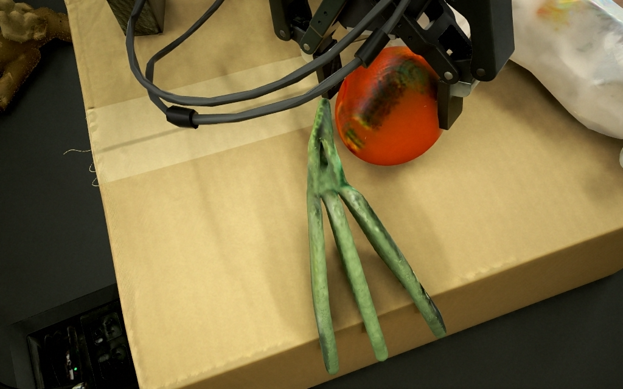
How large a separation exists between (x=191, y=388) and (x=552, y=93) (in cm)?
31.6

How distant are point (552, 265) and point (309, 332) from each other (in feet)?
0.630

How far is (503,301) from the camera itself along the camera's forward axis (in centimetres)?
46.3

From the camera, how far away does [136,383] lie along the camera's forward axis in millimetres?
563

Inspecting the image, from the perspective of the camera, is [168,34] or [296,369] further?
[168,34]

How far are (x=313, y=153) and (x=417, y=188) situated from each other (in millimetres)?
91

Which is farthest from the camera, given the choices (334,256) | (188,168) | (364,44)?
(188,168)

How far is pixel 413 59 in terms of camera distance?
0.311 m

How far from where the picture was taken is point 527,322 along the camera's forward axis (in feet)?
1.859

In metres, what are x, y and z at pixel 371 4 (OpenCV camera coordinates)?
(0.033, -0.106, 0.283)

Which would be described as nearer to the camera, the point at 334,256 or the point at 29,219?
the point at 334,256

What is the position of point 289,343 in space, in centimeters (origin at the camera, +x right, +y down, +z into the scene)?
(-1.4, 9.1, 30.9)

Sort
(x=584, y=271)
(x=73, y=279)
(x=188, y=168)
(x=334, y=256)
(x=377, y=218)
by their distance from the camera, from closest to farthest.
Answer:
(x=377, y=218)
(x=334, y=256)
(x=188, y=168)
(x=584, y=271)
(x=73, y=279)

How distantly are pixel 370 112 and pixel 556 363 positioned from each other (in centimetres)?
40.3

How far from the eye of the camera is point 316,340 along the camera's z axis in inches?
12.30

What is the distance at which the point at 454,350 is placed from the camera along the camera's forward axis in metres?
0.557

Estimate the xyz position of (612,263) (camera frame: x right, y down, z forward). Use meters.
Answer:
(0.292, 0.067, 0.492)

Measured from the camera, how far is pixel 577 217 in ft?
1.107

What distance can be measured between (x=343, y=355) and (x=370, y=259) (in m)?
0.119

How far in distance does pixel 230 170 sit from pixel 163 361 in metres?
0.134

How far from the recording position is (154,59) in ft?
1.112

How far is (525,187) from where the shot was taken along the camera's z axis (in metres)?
0.348

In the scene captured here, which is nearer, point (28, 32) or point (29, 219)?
point (29, 219)
